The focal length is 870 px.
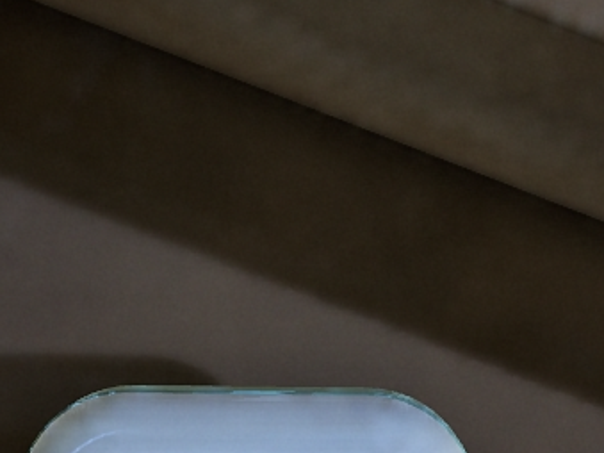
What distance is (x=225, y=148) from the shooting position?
144mm

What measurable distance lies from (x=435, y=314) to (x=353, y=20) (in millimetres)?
77

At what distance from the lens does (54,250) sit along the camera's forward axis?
145 mm

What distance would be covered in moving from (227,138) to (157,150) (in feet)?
0.04

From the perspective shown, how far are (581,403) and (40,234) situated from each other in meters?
0.09

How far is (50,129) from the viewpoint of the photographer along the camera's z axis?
0.14 m

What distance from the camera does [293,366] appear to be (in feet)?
0.47

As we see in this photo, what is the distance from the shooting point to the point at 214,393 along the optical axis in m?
0.10

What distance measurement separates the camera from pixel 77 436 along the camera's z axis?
0.310 ft

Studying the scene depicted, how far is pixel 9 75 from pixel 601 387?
11.1cm

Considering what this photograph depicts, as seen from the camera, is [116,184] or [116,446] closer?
[116,446]

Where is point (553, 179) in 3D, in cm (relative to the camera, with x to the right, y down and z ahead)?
(3.5, -0.7, 11.9)

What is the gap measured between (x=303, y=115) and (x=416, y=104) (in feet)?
0.14

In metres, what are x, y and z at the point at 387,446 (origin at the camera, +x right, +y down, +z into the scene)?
(0.009, 0.024, 0.092)

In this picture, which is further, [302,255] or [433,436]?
[302,255]

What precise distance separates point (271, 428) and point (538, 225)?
0.226ft

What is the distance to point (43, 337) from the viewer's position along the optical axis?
14.5cm

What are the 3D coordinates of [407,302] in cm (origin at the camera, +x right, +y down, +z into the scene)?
(1.7, 1.3, 14.3)

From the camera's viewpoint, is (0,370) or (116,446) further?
(0,370)

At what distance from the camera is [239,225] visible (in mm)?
144

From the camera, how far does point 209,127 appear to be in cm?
14.4
